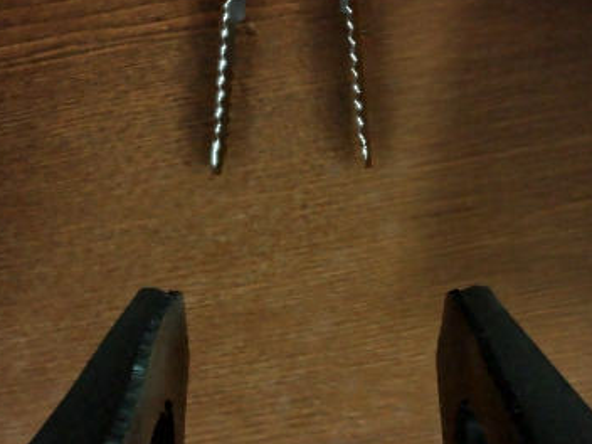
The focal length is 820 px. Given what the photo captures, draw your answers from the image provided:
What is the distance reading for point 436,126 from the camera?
24.0 centimetres

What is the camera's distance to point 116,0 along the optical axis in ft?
0.841

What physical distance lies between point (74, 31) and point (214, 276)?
0.089 metres

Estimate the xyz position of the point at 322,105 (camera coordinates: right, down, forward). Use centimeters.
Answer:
(0.8, -3.5, 24.5)

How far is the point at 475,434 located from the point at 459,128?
0.154m

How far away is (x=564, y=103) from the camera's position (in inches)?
9.32

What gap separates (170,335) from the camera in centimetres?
9.5

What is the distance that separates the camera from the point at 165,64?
25.2 cm

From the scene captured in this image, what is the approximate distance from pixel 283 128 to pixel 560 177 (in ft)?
0.266

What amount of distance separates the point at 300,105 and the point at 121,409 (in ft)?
0.597

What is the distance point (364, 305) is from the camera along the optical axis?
9.27 inches

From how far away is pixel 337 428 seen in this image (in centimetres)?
23.2

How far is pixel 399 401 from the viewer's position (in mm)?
231

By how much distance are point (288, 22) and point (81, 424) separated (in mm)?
193

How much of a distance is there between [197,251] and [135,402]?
0.171 m

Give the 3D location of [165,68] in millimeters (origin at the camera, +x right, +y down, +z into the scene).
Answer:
(-40, -47, 252)

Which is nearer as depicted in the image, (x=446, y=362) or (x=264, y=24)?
(x=446, y=362)

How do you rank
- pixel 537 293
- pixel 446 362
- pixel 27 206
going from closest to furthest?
pixel 446 362
pixel 537 293
pixel 27 206

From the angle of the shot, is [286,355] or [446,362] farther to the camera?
[286,355]

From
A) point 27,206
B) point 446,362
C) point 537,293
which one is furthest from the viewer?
point 27,206

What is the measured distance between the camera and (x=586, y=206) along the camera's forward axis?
0.232 metres

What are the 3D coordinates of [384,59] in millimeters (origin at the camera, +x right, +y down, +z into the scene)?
(26, -48, 244)
